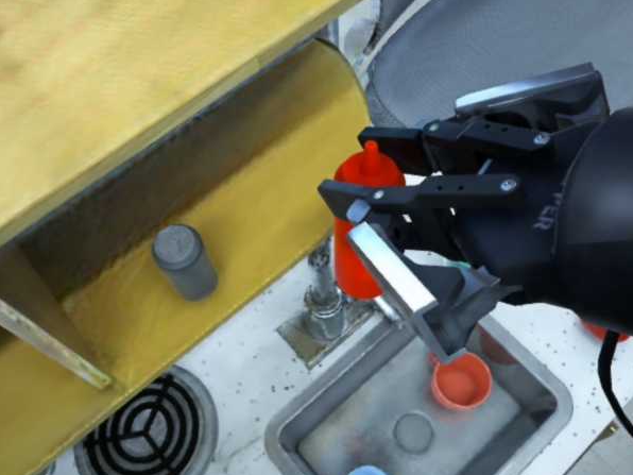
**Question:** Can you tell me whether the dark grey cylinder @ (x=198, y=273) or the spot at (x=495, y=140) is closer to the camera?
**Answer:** The spot at (x=495, y=140)

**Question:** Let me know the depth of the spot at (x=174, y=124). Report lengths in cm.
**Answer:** Approx. 22.2 cm

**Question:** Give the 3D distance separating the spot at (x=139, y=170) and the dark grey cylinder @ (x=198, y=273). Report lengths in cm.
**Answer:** Approx. 11.6 cm

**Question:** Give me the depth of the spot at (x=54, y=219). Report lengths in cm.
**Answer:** Approx. 40.4 cm

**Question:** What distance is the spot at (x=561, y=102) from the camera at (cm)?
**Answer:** Approx. 24.0 cm

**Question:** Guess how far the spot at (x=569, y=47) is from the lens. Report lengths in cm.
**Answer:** Approx. 88.6 cm

